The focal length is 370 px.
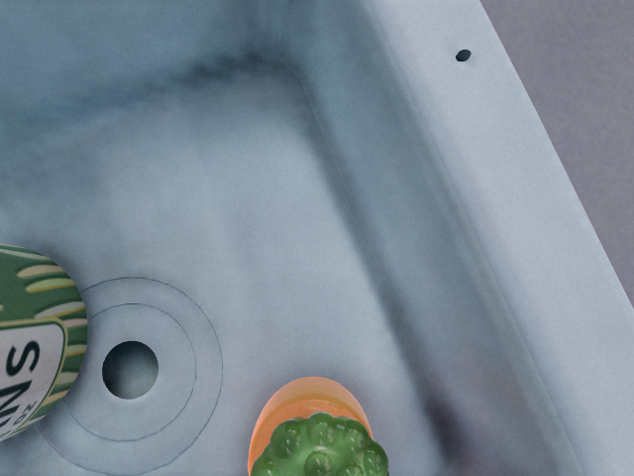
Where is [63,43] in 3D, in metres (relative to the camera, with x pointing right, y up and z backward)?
(-0.073, 0.056, -0.110)

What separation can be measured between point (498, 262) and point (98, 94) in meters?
0.135

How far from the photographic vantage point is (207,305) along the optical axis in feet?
0.412

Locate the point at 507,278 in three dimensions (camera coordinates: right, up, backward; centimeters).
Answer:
(3.9, -0.8, -7.5)

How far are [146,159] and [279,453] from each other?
0.105m

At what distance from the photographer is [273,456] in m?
0.080

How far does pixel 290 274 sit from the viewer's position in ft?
0.419

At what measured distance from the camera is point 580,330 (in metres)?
0.073

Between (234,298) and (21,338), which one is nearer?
(21,338)

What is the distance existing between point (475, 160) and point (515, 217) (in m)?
0.015

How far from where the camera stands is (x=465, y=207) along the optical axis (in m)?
0.078

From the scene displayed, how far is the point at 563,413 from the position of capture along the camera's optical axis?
72 mm

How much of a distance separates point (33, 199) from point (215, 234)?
0.205 feet

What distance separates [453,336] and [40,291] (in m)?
0.115

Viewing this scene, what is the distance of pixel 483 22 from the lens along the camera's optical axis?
0.272 ft

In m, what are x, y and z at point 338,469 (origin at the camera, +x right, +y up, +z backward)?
(0.005, -0.049, -0.078)

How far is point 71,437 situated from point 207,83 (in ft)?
0.412

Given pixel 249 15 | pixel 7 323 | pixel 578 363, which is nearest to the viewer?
pixel 578 363

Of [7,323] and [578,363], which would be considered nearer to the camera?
[578,363]

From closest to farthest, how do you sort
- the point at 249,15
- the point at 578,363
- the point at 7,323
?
the point at 578,363 → the point at 7,323 → the point at 249,15

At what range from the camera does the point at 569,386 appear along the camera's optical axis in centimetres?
7.1

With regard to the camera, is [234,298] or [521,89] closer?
[521,89]

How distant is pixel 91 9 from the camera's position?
104 mm
